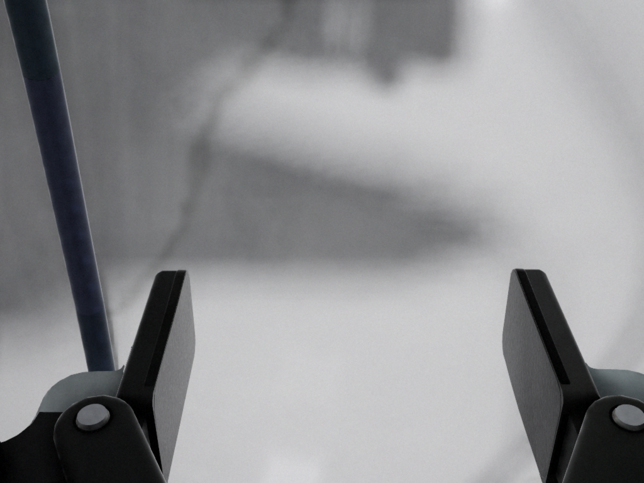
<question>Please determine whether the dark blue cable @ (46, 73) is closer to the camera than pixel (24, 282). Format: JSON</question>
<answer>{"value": true}</answer>
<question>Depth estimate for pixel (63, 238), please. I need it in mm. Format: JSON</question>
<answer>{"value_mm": 208}</answer>
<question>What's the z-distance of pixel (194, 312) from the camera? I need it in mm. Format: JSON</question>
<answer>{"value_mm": 281}</answer>
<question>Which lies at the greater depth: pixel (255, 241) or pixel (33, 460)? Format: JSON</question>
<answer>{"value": "pixel (255, 241)"}</answer>
